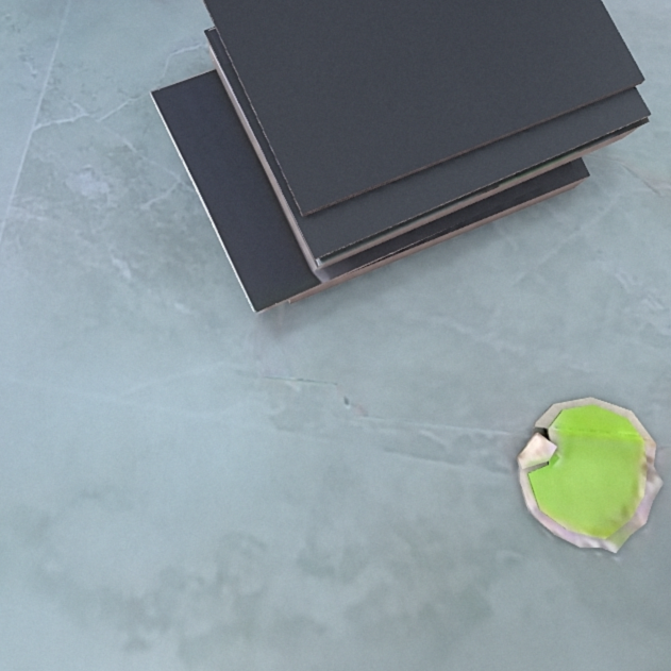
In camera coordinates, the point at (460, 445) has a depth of 0.55 m.
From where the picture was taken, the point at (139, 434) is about 0.51 m away.
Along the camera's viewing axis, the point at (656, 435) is 0.57 m out.
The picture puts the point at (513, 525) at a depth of 0.54 m.
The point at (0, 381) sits 0.51 m from the camera.
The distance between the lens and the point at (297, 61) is 0.49 m.
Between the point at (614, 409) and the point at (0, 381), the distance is 0.68 m.
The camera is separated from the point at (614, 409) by 0.57 m.
